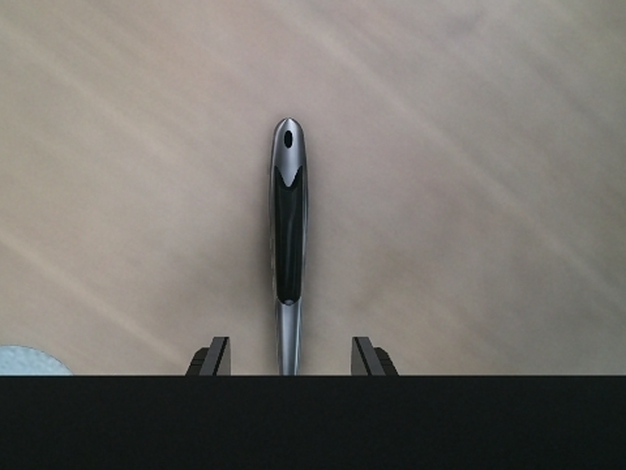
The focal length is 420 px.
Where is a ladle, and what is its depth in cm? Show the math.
Location: (284, 278)
Edges: (269, 246), (306, 246)
Size in the image = 306 − 269 = 37 px
Real size ≈ 1.9 cm
Depth = focal length × real size / size in the image = 420 × 1.9 / 37 = 21.6 cm
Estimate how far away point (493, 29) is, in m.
0.20
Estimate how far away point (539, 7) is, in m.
0.20
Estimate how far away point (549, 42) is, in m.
0.20
